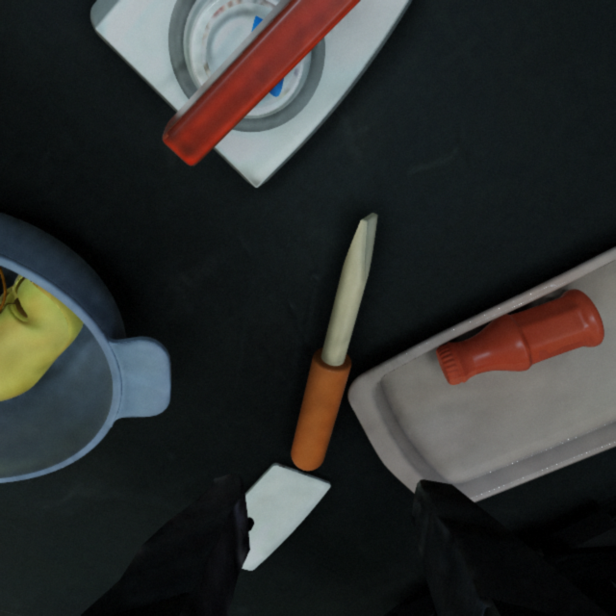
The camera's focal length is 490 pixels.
How far apart are the surface at 449,283 and the surface at 60,566 in real space, point to point, in cm?
32.5 centimeters
How far apart are the surface at 555,296 and the surface at 339,244 in real space, point to point, in cm?
11.8 centimeters
How far apart are the surface at 511,244 and the surface at 483,129 in real space, point to point, in cm?
5.9 centimeters
How far away from the viewer does the surface at 339,244 sit, in cm?
22.1 centimeters
